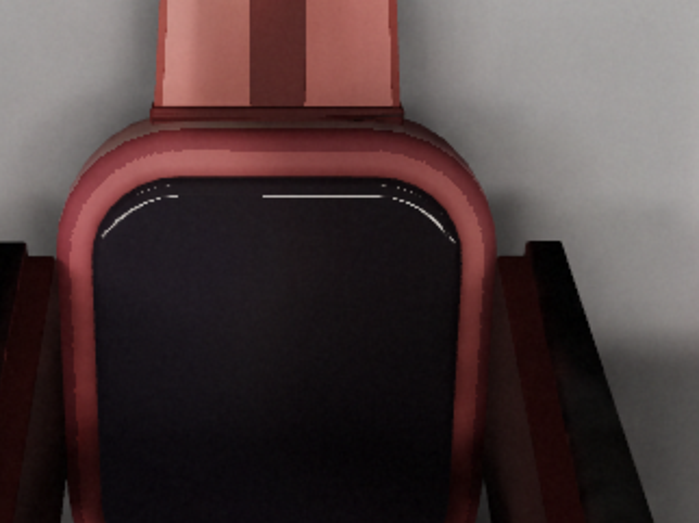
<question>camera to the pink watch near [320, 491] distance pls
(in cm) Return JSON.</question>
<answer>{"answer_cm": 15.3}</answer>
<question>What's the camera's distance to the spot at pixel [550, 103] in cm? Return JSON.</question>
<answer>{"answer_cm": 15.7}</answer>
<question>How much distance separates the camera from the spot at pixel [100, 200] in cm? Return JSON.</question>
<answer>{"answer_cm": 14.2}</answer>
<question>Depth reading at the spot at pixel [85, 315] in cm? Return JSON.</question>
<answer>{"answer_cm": 14.6}</answer>
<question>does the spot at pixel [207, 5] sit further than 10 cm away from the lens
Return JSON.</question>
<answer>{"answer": true}</answer>
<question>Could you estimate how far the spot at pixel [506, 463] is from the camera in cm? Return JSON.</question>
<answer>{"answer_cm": 14.1}</answer>
